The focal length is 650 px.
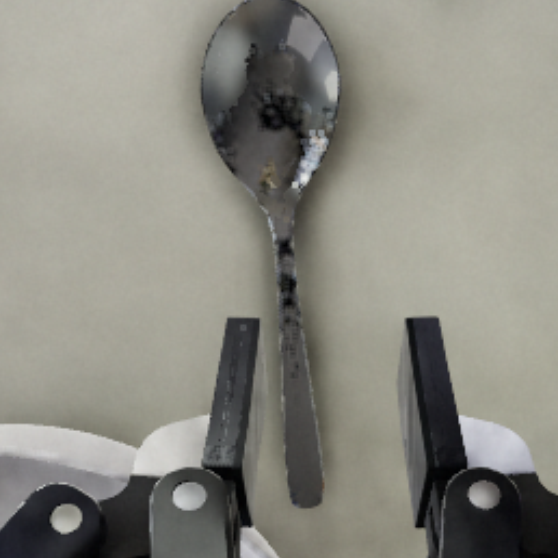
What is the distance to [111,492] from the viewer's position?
225mm

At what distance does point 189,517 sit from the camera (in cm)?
9.1

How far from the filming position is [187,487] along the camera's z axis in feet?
0.311

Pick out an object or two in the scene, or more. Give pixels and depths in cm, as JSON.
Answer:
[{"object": "silver spoon", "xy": [254, 115], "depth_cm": 18.9}]

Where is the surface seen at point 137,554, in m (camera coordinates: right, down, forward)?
(-0.022, 0.042, 0.092)

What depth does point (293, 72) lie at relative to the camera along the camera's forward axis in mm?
180

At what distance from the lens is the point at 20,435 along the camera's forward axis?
176 millimetres

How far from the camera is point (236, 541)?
103mm

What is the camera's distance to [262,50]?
0.175 metres

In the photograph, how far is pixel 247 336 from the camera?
0.124 metres

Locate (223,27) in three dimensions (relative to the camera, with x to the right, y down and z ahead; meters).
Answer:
(-0.015, -0.067, 0.163)
